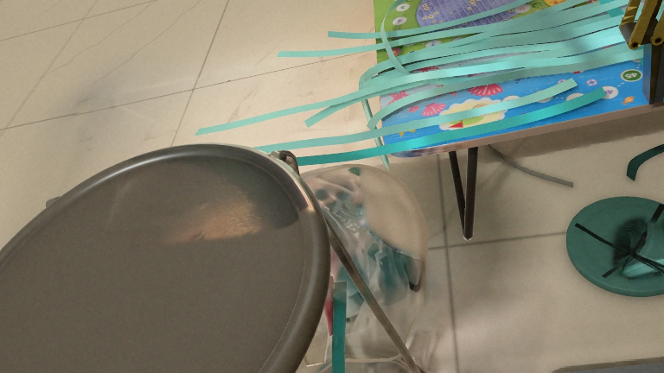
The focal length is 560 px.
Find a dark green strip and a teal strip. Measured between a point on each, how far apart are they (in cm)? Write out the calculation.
Dark green strip: at (648, 155), depth ≈ 89.4 cm
Teal strip: at (386, 149), depth ≈ 63.5 cm
Gap across the image ≈ 44.5 cm
Depth gap = 89.4 − 63.5 = 25.9 cm
Distance = √(gap across the image² + depth gap²) = √(44.5² + 25.9²) = 51.5 cm
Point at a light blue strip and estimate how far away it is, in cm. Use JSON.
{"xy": [461, 115], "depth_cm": 63.9}
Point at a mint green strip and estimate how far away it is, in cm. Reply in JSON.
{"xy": [465, 19], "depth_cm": 76.7}
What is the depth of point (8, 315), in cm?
39.5
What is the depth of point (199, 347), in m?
0.33
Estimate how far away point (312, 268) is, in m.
0.34
